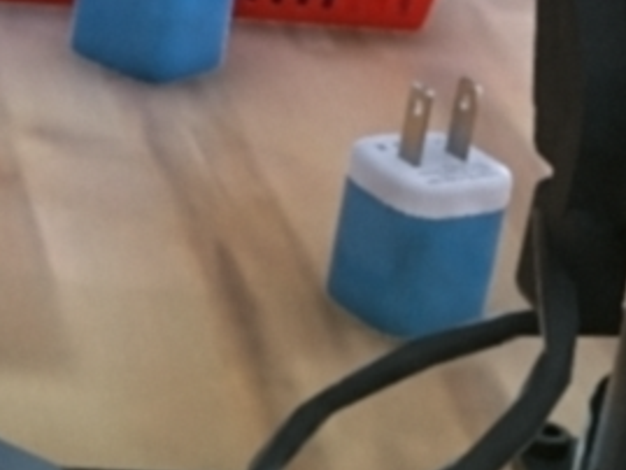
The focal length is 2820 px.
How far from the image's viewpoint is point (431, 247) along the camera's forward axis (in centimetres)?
57.5

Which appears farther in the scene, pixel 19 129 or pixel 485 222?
pixel 19 129

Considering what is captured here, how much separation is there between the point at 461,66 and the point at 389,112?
48 mm

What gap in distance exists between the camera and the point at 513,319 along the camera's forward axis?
449 millimetres

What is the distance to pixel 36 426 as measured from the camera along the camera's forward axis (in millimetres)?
524

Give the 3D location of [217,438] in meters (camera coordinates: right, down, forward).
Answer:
(-0.018, 0.038, 0.532)

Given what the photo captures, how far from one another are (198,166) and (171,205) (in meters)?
0.026

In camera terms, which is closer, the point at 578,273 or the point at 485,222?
the point at 578,273

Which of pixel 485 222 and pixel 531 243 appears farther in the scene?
pixel 485 222

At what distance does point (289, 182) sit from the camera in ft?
2.145

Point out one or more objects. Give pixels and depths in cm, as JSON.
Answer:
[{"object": "adapter", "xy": [406, 217], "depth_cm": 57.3}]

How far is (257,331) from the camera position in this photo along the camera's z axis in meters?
0.577

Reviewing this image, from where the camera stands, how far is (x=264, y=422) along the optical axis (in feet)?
1.774

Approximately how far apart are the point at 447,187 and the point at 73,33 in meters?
0.165

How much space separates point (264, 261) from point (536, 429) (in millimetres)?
228

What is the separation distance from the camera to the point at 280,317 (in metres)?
0.585

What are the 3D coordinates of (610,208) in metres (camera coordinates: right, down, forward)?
(0.042, -0.004, 0.396)

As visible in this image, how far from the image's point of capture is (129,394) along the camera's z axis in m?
0.542
